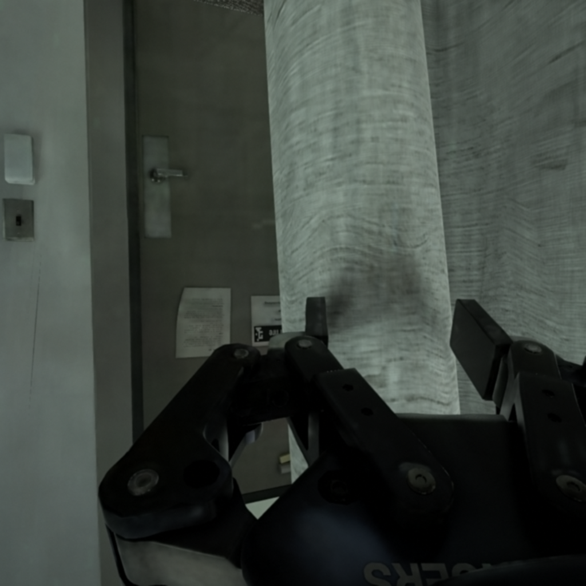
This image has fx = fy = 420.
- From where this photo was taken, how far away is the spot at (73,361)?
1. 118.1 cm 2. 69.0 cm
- 1
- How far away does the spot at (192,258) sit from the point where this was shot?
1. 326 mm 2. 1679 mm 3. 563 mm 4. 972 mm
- 2
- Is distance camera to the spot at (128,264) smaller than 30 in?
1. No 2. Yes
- 1
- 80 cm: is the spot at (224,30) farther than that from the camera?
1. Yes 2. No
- 1
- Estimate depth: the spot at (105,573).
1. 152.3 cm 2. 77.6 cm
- 1
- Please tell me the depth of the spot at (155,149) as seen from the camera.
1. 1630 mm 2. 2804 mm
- 1
